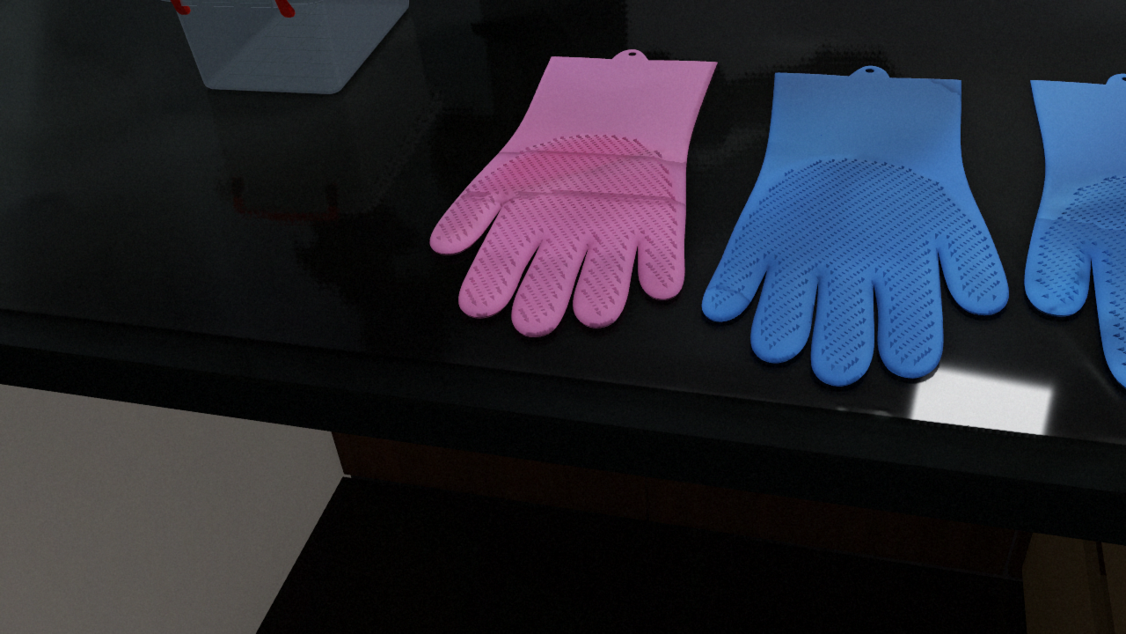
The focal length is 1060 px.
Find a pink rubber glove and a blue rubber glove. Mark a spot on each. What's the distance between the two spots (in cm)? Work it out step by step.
Pink rubber glove: at (610, 184), depth ≈ 65.8 cm
Blue rubber glove: at (881, 212), depth ≈ 61.2 cm
Offset in the image plane ≈ 15.6 cm
Depth offset = 65.8 − 61.2 = 4.6 cm
Straight-line distance = √(offset in the image plane² + depth offset²) = √(15.6² + 4.6²) = 16.3 cm
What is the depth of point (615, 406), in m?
0.518
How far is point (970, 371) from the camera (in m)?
0.518
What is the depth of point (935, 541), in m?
1.349
